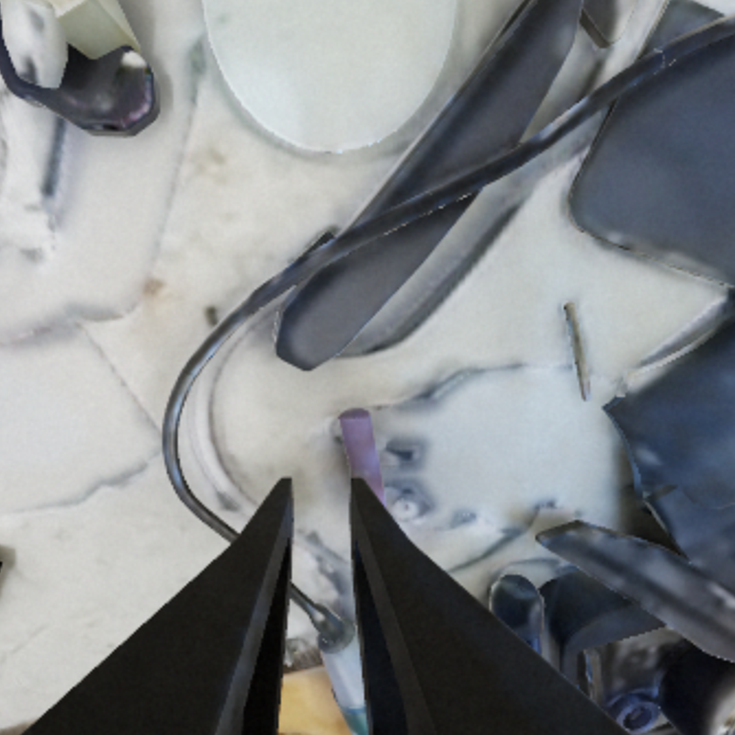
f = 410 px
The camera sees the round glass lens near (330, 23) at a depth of 4.0 inches.
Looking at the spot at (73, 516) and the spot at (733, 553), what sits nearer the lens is the spot at (73, 516).
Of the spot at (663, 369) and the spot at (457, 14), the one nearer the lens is the spot at (457, 14).
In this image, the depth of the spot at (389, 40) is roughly 4.2 inches.
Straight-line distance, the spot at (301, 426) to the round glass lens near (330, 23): 4.1 inches.
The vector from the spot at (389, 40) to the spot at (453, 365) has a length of 3.4 inches.
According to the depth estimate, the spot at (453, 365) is 5.5 inches from the camera.
